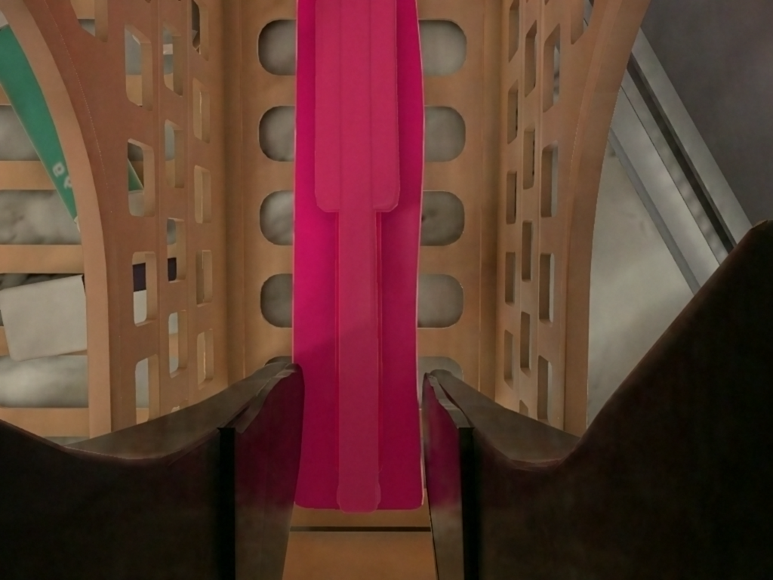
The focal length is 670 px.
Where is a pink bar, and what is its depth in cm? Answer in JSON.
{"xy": [363, 103], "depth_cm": 12.9}
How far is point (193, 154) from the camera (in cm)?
16.0
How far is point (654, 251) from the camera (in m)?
0.197
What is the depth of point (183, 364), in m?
0.156
